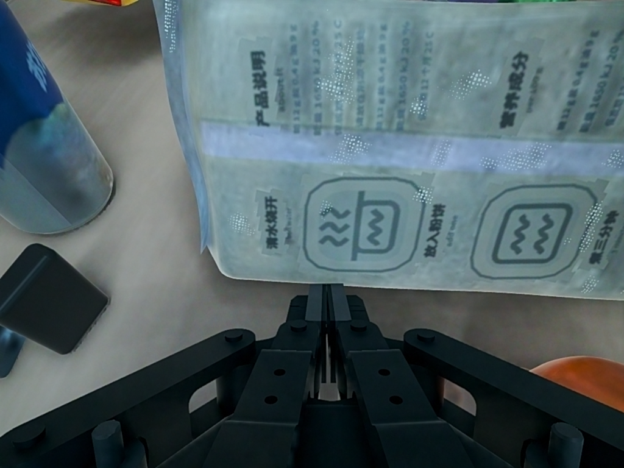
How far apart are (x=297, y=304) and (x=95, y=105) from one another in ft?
0.79

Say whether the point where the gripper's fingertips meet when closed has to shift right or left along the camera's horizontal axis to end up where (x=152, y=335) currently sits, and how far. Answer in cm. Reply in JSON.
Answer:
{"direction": "left", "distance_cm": 8.3}

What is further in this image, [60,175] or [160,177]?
[160,177]

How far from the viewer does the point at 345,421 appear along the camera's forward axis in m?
0.07

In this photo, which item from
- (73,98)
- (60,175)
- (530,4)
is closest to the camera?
(530,4)

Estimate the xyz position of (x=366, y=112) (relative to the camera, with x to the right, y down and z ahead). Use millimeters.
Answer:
(17, -39, 118)

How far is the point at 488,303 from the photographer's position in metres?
0.18

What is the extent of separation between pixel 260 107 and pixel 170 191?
131 millimetres

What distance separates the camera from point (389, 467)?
0.05 meters

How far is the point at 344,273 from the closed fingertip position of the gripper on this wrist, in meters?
0.02

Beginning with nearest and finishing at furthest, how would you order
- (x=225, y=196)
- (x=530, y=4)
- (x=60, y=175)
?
(x=530, y=4)
(x=225, y=196)
(x=60, y=175)

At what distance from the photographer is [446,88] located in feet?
0.38

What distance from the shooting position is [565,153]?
121mm

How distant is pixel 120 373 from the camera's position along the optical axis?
0.17 m

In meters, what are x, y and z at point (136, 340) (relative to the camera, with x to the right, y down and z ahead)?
(-0.084, 0.051, 0.179)

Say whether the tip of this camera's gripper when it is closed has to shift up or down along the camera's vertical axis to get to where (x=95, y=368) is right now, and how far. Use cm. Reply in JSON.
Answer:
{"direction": "down", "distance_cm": 3.1}

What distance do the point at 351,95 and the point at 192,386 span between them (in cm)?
9.4

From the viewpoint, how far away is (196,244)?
0.683 ft

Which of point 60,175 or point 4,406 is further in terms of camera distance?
point 60,175

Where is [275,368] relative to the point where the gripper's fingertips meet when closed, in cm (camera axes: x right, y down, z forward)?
(-1.4, -0.2, -6.8)

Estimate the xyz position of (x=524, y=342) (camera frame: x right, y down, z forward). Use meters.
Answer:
(0.099, 0.050, 0.174)

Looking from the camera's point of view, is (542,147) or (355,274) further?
(355,274)

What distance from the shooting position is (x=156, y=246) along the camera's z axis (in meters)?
0.21

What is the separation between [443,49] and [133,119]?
0.760 ft

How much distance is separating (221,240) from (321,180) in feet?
0.16

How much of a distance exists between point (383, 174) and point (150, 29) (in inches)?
12.41

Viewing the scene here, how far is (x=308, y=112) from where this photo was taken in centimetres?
12.0
